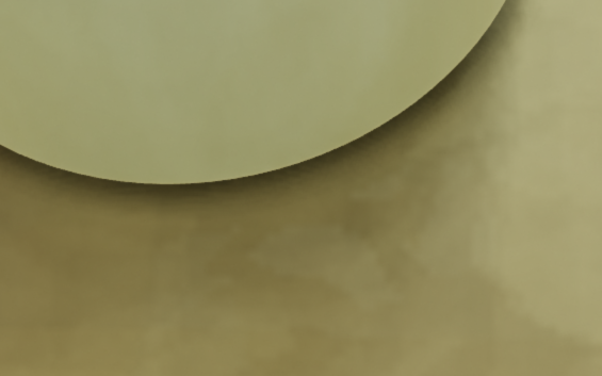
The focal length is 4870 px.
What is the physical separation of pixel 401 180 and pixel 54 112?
42mm

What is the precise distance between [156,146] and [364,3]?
30mm

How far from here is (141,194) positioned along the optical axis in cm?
54.5

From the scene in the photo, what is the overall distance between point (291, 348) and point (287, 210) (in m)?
0.018

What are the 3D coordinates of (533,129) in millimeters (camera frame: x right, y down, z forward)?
(26, -7, 542)

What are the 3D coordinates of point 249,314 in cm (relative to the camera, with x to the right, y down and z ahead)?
(-0.6, 1.4, 53.5)

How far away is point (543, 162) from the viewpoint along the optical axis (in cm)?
53.9

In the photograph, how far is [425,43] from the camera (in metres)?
0.528

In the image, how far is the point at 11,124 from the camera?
1.747ft

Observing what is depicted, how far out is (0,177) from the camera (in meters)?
0.550

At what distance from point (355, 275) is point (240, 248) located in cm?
1.4

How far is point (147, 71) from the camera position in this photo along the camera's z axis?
0.513 metres

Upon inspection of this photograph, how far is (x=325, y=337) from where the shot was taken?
1.744 feet

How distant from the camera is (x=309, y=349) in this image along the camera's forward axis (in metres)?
0.531

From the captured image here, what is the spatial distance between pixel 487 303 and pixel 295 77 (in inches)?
1.35

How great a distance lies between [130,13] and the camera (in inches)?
19.78

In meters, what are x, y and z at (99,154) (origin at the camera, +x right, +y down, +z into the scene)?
(-0.022, -0.004, 0.531)
